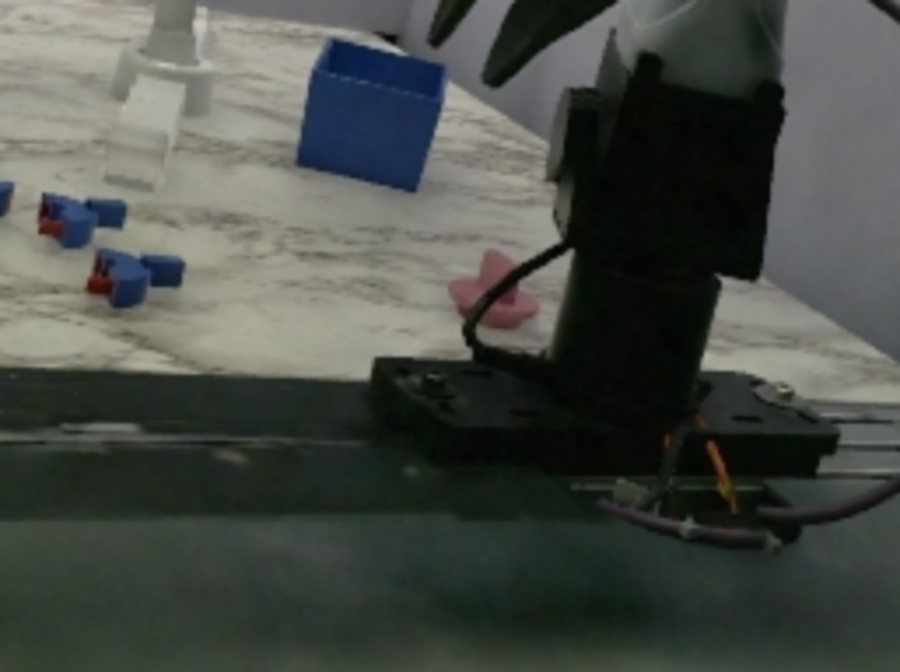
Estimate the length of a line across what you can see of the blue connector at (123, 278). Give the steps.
Actual span ≈ 3.8 cm
Opposite edges: (91, 275), (181, 285)
Apparent span = √((181 − 91)² + (285 − 275)²) = 91 px
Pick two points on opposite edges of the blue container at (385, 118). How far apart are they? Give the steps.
Actual span ≈ 7.4 cm
Opposite edges: (304, 99), (433, 130)
Apparent span = √((433 − 304)² + (130 − 99)²) = 133 px
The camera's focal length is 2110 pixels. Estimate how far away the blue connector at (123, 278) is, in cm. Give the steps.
Distance from the camera = focal length × actual span / apparent span = 2110 × 3.8 / 91 = 88.1 cm
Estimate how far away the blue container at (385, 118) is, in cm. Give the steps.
Distance from the camera = focal length × actual span / apparent span = 2110 × 7.4 / 133 = 117.4 cm
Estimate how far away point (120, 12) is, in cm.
147.9
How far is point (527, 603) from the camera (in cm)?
70.0
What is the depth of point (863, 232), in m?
1.220
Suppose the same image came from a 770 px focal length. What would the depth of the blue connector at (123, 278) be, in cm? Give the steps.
Distance from the camera = focal length × actual span / apparent span = 770 × 3.8 / 91 = 32.2 cm
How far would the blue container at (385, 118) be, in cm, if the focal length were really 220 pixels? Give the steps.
Distance from the camera = focal length × actual span / apparent span = 220 × 7.4 / 133 = 12.2 cm
